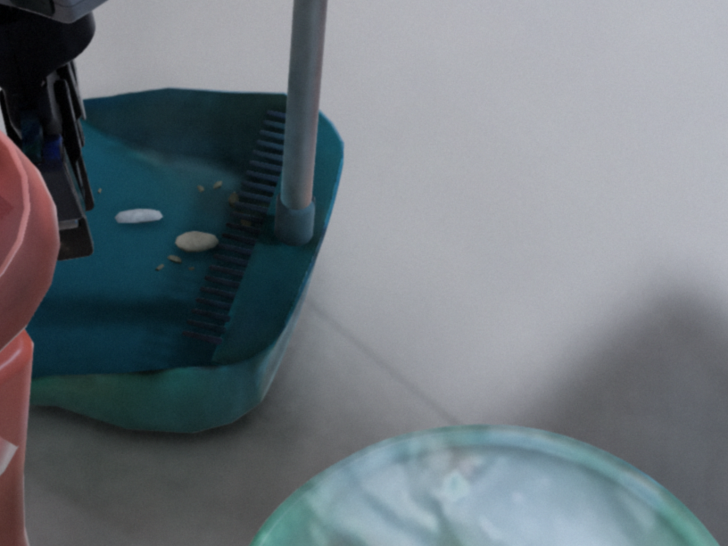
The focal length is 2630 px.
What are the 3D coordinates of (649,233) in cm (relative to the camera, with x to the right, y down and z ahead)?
(18.1, -2.5, 166.3)

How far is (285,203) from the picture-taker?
4.926 ft

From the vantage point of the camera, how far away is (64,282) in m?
1.606

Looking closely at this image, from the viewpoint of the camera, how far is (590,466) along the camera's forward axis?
1270mm

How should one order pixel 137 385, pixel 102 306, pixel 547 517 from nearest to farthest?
1. pixel 547 517
2. pixel 137 385
3. pixel 102 306

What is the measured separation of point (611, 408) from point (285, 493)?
0.678 feet

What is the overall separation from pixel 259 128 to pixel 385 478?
41.9 centimetres

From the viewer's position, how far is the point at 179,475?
153.3 centimetres

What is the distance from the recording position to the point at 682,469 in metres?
1.558

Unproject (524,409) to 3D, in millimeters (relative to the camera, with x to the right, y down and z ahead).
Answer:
(96, 82, 1577)

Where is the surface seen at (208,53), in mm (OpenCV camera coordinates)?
(-102, -145, 1729)

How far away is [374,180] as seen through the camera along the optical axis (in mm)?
1674

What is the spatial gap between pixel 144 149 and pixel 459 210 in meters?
0.204

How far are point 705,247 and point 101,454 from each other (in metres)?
0.408

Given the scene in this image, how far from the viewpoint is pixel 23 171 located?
0.733 metres

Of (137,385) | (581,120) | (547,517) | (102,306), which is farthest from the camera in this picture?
(581,120)

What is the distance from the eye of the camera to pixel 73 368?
1.569 metres

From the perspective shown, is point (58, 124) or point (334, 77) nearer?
point (58, 124)

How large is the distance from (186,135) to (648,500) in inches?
19.83

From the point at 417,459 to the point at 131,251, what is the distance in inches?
15.99

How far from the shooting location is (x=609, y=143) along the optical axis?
1.706 meters

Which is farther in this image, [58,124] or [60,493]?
[60,493]

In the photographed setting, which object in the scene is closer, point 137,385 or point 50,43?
point 50,43
